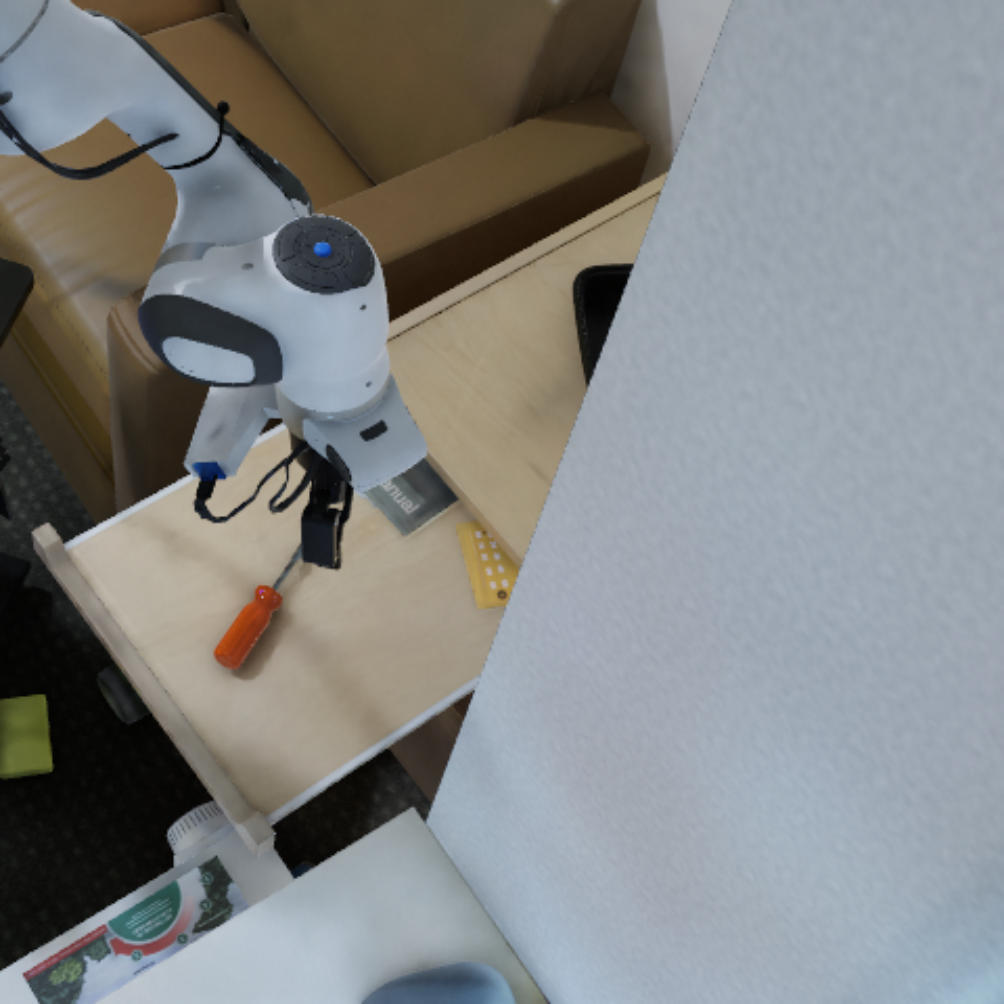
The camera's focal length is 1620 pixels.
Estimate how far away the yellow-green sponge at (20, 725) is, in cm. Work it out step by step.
True span ≈ 11.2 cm
Edges: (18, 696), (26, 775)
Apparent span = √((26 - 18)² + (775 - 696)²) = 79 px
Distance = focal length × true span / apparent span = 1620 × 11.2 / 79 = 229.7 cm
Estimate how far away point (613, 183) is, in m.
1.984
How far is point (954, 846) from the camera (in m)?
0.738
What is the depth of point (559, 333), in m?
1.739
